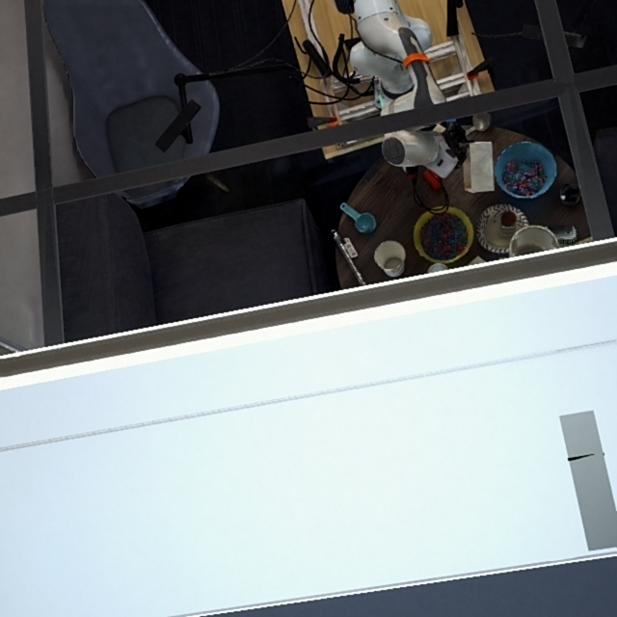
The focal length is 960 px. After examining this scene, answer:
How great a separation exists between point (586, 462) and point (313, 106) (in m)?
2.434

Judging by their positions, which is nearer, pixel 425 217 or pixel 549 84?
pixel 549 84

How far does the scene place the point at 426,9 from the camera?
130.34 inches

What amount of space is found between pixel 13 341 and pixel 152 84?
141.8 cm

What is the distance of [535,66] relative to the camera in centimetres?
402.0

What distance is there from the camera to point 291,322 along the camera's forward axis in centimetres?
110.9

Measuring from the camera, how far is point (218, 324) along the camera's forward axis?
107.6 cm

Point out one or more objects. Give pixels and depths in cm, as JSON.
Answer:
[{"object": "blue bowl", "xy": [543, 157], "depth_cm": 279.2}, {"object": "blue measuring scoop", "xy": [362, 222], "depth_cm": 288.3}, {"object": "paper cup", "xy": [393, 252], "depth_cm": 280.0}, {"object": "long thin rod", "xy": [346, 245], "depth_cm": 287.6}, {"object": "yellow bowl", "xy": [418, 246], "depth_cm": 278.5}]

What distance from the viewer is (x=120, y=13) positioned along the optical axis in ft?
12.135

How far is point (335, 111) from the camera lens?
10.643 ft

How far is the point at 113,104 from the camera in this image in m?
3.991

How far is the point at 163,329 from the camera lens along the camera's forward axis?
106.4cm

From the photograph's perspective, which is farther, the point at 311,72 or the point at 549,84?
the point at 311,72

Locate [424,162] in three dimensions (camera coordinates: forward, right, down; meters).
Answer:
(2.489, 0.302, -0.380)

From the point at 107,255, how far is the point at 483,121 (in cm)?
139.0

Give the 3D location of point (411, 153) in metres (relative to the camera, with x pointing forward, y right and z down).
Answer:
(2.410, 0.259, -0.390)

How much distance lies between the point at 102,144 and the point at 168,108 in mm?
305

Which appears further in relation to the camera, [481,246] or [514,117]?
[514,117]
